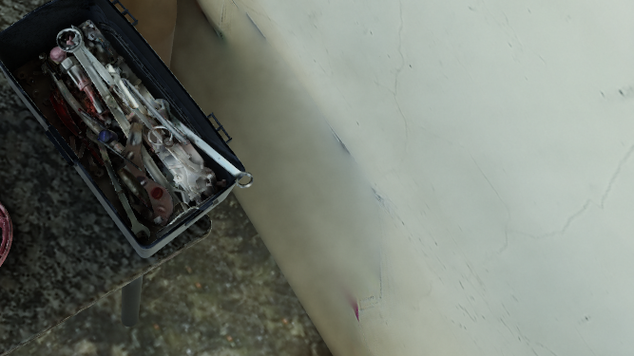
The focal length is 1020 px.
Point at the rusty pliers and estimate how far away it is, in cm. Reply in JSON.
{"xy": [159, 203], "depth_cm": 118.5}
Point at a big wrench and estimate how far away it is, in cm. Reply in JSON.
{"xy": [180, 157], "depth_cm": 121.1}
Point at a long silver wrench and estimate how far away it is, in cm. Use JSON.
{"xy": [121, 121], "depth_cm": 122.0}
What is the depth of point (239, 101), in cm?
169.7
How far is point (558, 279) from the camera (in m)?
1.015
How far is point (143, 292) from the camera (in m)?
1.905
